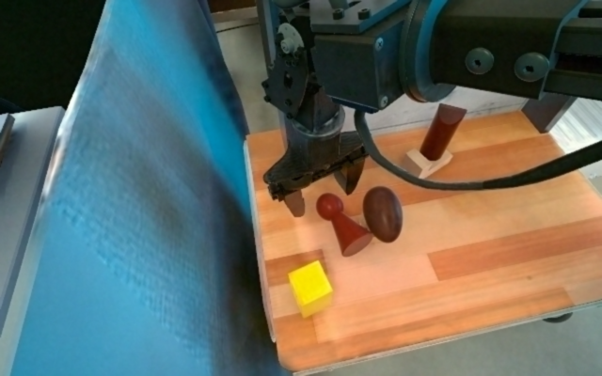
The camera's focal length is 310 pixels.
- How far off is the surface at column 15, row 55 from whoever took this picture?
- 0.821 meters
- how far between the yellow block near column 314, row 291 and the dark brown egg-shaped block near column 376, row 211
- 0.102 meters
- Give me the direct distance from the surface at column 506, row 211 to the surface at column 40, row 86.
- 1.183 meters
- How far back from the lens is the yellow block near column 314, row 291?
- 0.256 meters
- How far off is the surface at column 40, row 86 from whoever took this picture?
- 0.903 meters
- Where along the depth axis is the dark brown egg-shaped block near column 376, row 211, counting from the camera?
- 0.305 meters
